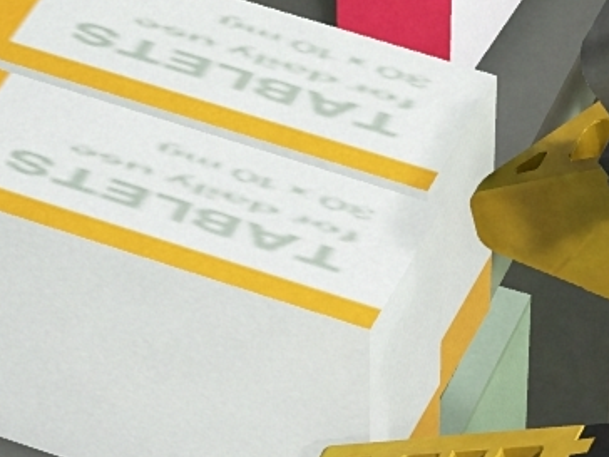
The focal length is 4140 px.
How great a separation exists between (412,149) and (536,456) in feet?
0.26

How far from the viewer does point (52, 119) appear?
0.76 metres

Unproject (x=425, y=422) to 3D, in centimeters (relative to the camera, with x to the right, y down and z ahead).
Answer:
(2.3, 3.7, 78.0)

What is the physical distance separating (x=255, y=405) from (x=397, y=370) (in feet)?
0.09

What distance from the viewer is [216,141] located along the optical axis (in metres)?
0.76

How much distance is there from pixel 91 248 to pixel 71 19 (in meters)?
0.06

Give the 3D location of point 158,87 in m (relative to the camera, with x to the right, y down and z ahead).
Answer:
(-0.027, -0.026, 0.770)

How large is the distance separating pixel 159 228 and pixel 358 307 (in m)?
0.04

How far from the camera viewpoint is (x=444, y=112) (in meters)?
0.76

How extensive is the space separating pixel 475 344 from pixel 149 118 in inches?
7.18

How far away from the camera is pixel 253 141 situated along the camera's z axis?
0.76m

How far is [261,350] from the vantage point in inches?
29.26

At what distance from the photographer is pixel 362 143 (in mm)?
759

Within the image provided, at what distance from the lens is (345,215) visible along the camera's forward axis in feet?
2.45

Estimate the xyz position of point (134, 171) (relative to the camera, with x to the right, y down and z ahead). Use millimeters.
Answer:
(-31, -10, 754)

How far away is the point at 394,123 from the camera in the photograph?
2.501 feet

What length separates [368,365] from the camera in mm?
733

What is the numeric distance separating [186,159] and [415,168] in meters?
0.04
